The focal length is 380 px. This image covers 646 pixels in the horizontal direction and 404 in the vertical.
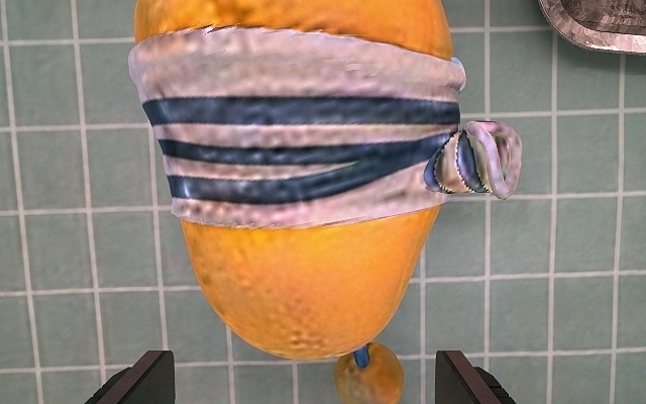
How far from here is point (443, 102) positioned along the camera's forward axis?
129mm

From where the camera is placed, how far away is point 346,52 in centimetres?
10.5

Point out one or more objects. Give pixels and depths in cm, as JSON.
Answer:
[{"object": "yellow plush toy", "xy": [373, 142], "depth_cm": 11.7}]

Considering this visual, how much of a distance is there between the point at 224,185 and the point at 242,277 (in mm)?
33

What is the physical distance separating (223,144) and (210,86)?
0.056ft

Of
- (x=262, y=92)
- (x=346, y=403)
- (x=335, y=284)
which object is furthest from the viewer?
(x=346, y=403)

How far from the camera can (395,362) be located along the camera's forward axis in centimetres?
16.9

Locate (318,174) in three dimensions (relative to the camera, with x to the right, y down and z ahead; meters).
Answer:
(-0.001, -0.009, 0.116)

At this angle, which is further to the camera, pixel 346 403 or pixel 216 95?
pixel 346 403

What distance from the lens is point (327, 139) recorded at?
0.113 meters

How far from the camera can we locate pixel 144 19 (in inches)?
4.63

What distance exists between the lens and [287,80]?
0.351 feet

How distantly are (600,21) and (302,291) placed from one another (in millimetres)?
224

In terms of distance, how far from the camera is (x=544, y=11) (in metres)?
0.195

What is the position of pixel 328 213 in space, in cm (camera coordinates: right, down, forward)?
(0.2, 0.4, 11.9)

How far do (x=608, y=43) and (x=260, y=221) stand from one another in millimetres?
205

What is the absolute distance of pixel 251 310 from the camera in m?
0.134

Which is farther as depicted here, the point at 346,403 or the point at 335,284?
the point at 346,403
